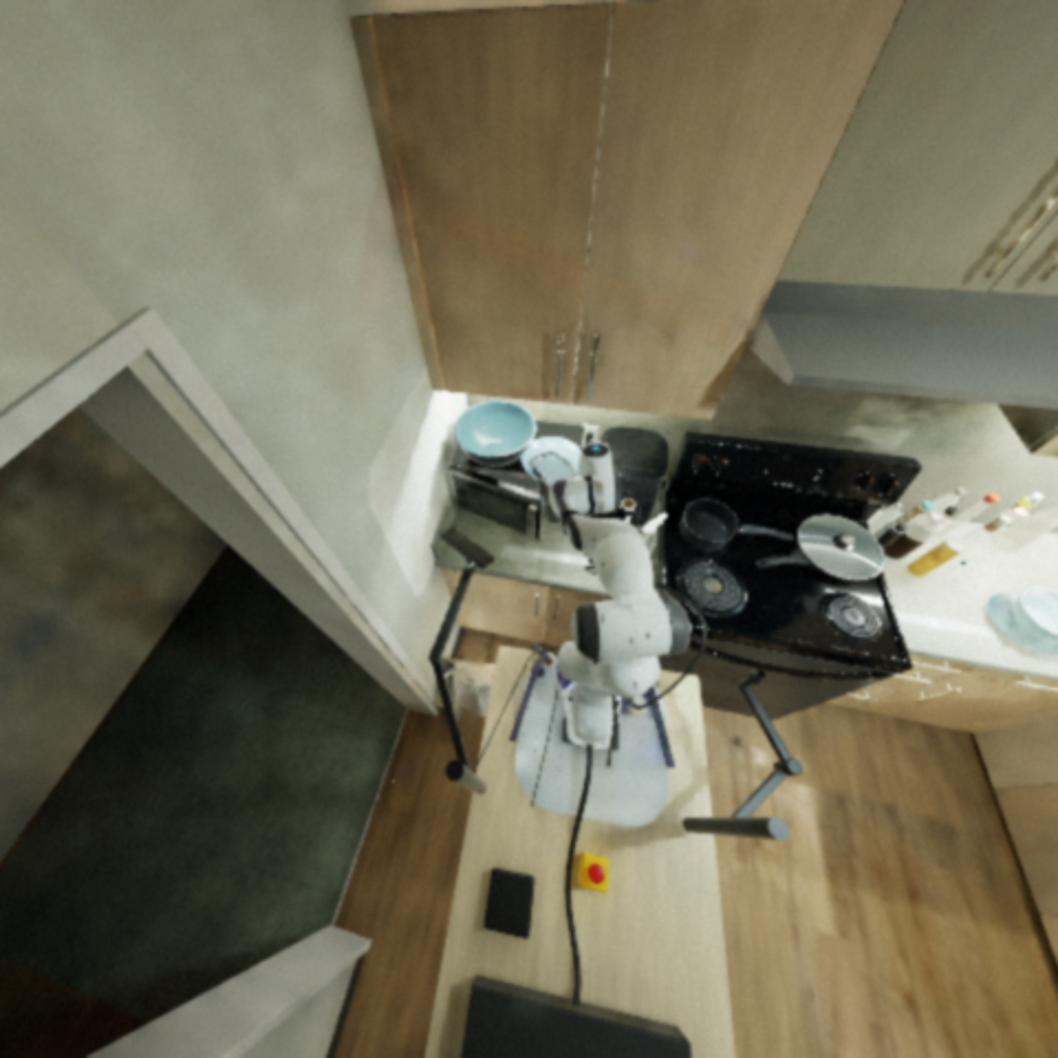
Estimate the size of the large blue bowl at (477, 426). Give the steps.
True span ~ 29.8 cm
Opposite edges: (454, 434), (535, 434)
Span in the image = 535 - 454 = 81 px
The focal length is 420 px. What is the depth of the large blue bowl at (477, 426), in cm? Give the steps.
Distance from the camera = focal length * true span / span in the image = 420 * 29.8 / 81 = 154.5 cm
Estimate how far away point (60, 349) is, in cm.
41.8
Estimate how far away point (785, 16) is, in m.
0.622
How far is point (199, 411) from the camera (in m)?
0.563
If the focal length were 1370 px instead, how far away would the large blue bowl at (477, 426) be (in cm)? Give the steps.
Distance from the camera = focal length * true span / span in the image = 1370 * 29.8 / 81 = 504.0 cm
